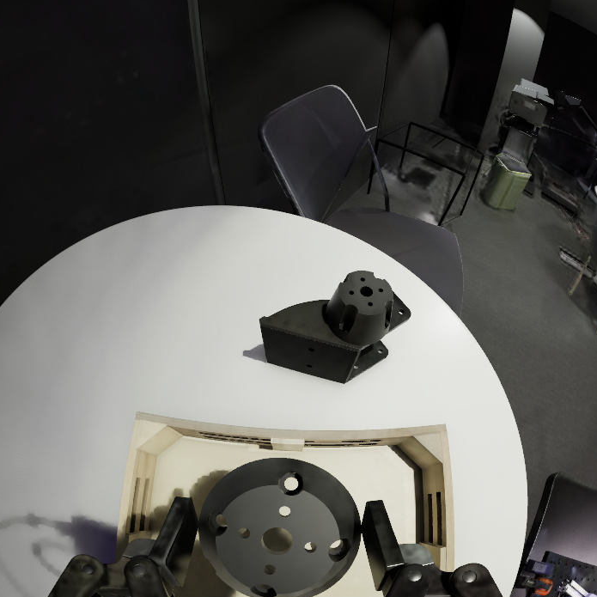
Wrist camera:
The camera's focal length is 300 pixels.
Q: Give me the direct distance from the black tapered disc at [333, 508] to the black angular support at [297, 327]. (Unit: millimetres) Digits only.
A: 180
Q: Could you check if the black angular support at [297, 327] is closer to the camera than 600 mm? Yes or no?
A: Yes.
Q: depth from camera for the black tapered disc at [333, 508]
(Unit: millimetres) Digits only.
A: 96
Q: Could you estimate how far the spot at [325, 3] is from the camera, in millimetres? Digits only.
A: 895
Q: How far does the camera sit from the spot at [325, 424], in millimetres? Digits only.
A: 298
